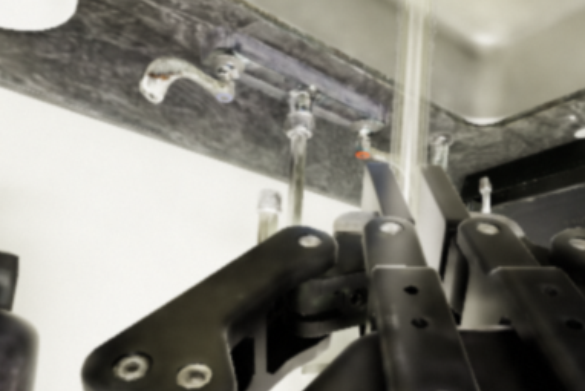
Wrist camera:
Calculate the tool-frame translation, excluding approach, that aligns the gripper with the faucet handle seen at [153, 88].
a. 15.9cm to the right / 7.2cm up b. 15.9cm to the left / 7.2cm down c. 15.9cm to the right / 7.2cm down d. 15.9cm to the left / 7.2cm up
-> b
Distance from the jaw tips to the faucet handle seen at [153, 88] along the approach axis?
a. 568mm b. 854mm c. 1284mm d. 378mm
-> d
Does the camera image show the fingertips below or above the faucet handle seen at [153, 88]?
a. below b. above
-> a
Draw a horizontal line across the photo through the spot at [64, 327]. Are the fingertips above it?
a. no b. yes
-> b
